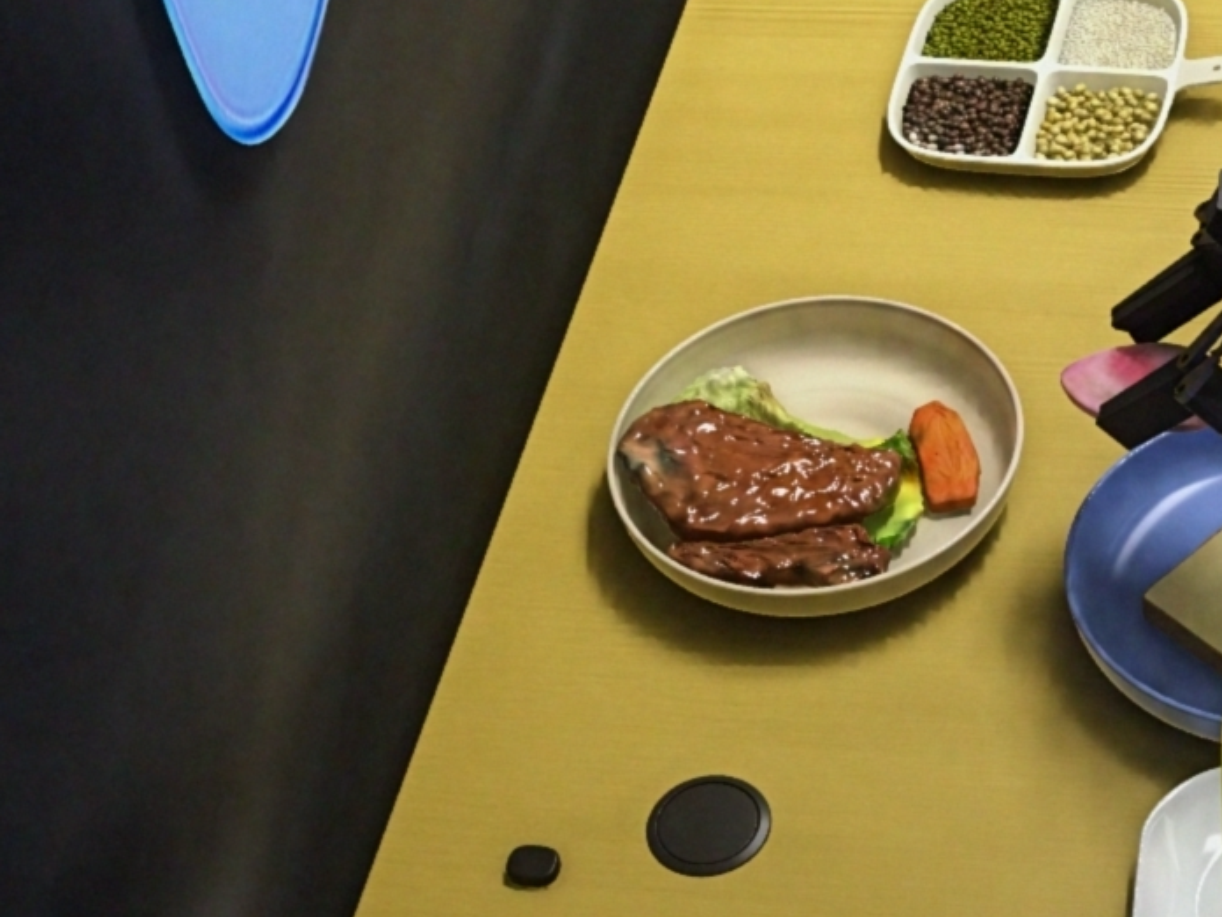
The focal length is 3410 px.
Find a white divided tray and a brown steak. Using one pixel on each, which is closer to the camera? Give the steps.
White divided tray: pixel (1189, 71), depth ≈ 189.2 cm
Brown steak: pixel (701, 473), depth ≈ 167.9 cm
Compare the depths: 167.9 < 189.2
Closer: brown steak
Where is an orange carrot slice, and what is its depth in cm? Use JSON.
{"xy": [947, 445], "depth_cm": 170.7}
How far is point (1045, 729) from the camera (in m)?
1.587
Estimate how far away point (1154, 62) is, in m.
1.918
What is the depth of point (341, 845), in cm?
170.0
